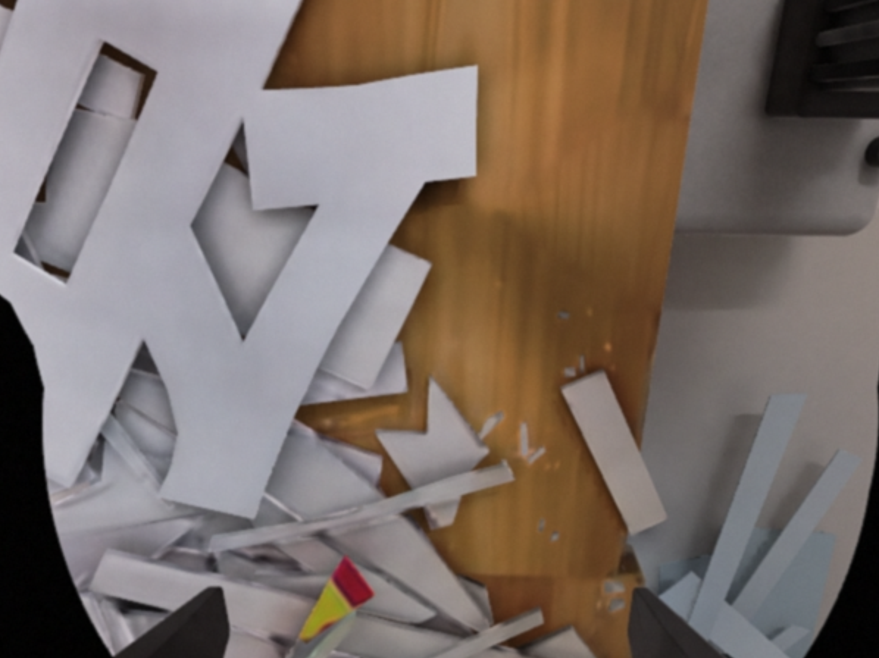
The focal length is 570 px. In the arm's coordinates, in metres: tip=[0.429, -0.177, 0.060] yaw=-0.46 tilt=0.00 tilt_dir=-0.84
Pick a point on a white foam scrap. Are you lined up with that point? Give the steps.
White foam scrap: pixel (421, 461)
Where the gripper would land: (442, 360)
Gap right in the picture ≈ -0.011 m
Gap up in the picture ≈ -0.050 m
Picture right, in the arm's axes = (cos(yaw), sin(yaw)) = (cos(-0.46), sin(-0.46)) = (0.896, -0.444)
Picture up, in the arm's axes = (-sin(yaw), cos(yaw)) = (0.444, 0.896)
Move = gap right × picture right + gap up × picture up = -0.011 × (0.896, -0.444) + (-0.050) × (0.444, 0.896) = (-0.032, -0.040) m
New position = tip + move = (0.429, -0.177) + (-0.032, -0.040) = (0.397, -0.217) m
Length of the move = √((-0.032)² + (-0.040)²) = 0.051 m
Lined up (within 0.02 m)? 0.051 ≥ 0.02, so no
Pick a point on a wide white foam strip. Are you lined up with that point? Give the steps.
Wide white foam strip: pixel (626, 475)
Where the gripper would land: (442, 360)
Gap right in the picture ≈ 0.086 m
Gap up in the picture ≈ -0.057 m
Picture right, in the arm's axes = (cos(yaw), sin(yaw)) = (cos(-0.46), sin(-0.46)) = (0.896, -0.444)
Picture up, in the arm's axes = (-sin(yaw), cos(yaw)) = (0.444, 0.896)
Move = gap right × picture right + gap up × picture up = 0.086 × (0.896, -0.444) + (-0.057) × (0.444, 0.896) = (0.052, -0.089) m
New position = tip + move = (0.429, -0.177) + (0.052, -0.089) = (0.481, -0.266) m
Length of the move = √(0.052² + (-0.089)²) = 0.103 m
Lined up (within 0.02 m)? 0.103 ≥ 0.02, so no
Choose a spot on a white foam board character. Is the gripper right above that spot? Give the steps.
White foam board character: pixel (113, 304)
Where the gripper would land: (442, 360)
Gap right in the picture ≈ -0.129 m
Gap up in the picture ≈ 0.032 m
Picture right, in the arm's axes = (cos(yaw), sin(yaw)) = (cos(-0.46), sin(-0.46)) = (0.896, -0.444)
Picture up, in the arm's axes = (-sin(yaw), cos(yaw)) = (0.444, 0.896)
Move = gap right × picture right + gap up × picture up = -0.129 × (0.896, -0.444) + 0.032 × (0.444, 0.896) = (-0.101, 0.086) m
New position = tip + move = (0.429, -0.177) + (-0.101, 0.086) = (0.328, -0.091) m
Length of the move = √((-0.101)² + 0.086²) = 0.133 m
Lined up (within 0.02 m)? 0.133 ≥ 0.02, so no
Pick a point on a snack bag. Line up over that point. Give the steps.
Snack bag: pixel (349, 585)
Where the gripper would land: (442, 360)
Gap right in the picture ≈ -0.041 m
Gap up in the picture ≈ -0.092 m
Picture right, in the arm's axes = (cos(yaw), sin(yaw)) = (cos(-0.46), sin(-0.46)) = (0.896, -0.444)
Picture up, in the arm's axes = (-sin(yaw), cos(yaw)) = (0.444, 0.896)
Move = gap right × picture right + gap up × picture up = -0.041 × (0.896, -0.444) + (-0.092) × (0.444, 0.896) = (-0.078, -0.064) m
New position = tip + move = (0.429, -0.177) + (-0.078, -0.064) = (0.351, -0.241) m
Length of the move = √((-0.078)² + (-0.064)²) = 0.101 m
Lined up already (within 0.02 m)? 0.101 ≥ 0.02, so no
